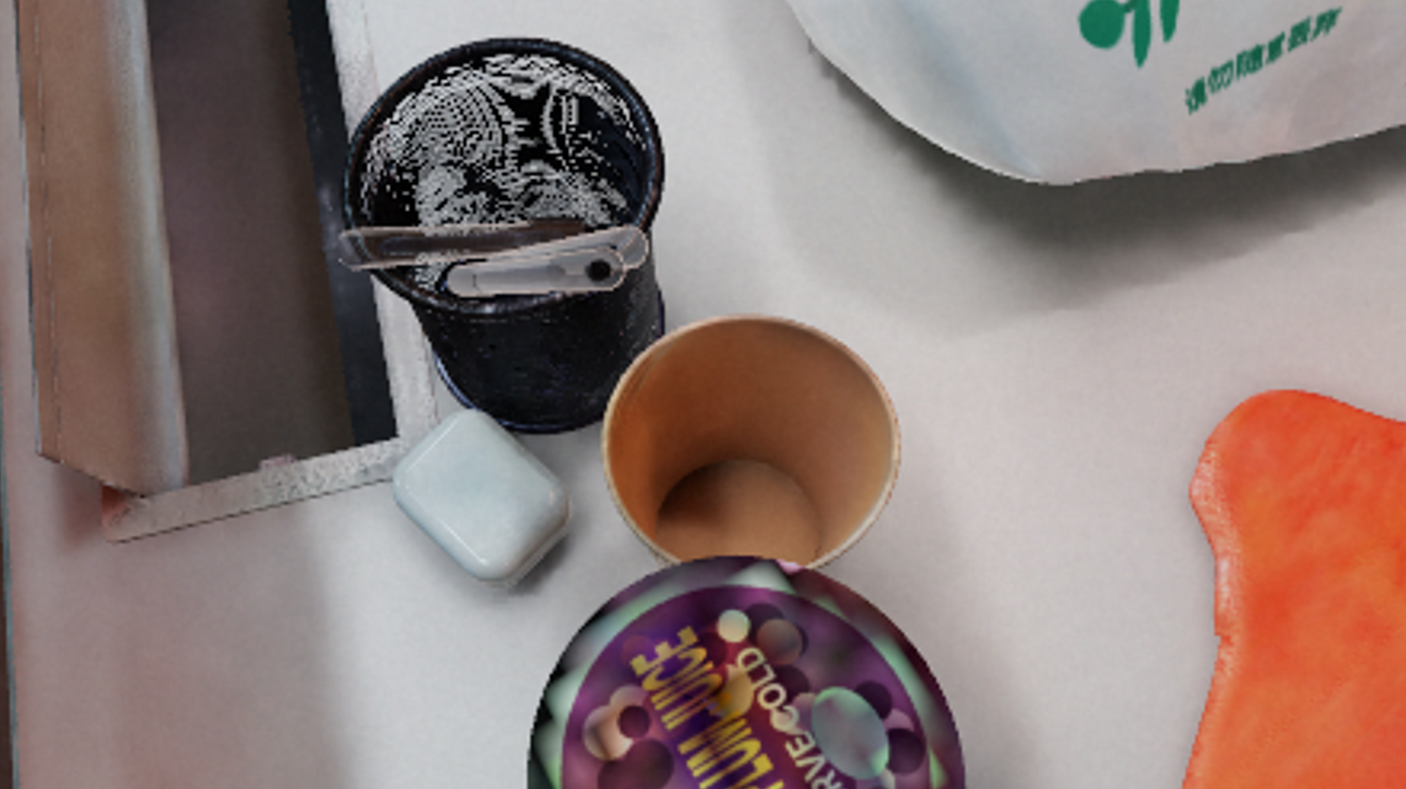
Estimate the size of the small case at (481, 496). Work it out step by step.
Physical span: about 5.5 cm
Edge pixels: (422, 443), (542, 552)
Apparent span = sqrt((542 - 422)^2 + (552 - 443)^2) = 162 px
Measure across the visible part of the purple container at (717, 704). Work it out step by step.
Physical span: about 9.4 cm
Edge pixels: (527, 785), (965, 785)
Apparent span = 965 - 527 = 438 px
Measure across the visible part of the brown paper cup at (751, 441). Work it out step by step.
Physical span: about 7.6 cm
Edge pixels: (601, 438), (900, 444)
Apparent span = sqrt((900 - 601)^2 + (444 - 438)^2) = 299 px
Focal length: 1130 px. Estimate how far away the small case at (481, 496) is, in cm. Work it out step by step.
Depth = focal length * physical span / apparent span = 1130 * 5.5 / 162 = 38.4 cm
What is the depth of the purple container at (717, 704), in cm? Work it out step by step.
Depth = focal length * physical span / apparent span = 1130 * 9.4 / 438 = 24.3 cm
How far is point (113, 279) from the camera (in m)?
0.419
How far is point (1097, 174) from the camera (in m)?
0.341
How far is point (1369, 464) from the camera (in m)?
0.361
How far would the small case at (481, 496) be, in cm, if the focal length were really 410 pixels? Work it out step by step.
Depth = focal length * physical span / apparent span = 410 * 5.5 / 162 = 13.9 cm
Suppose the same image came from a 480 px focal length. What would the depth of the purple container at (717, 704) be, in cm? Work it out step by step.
Depth = focal length * physical span / apparent span = 480 * 9.4 / 438 = 10.3 cm
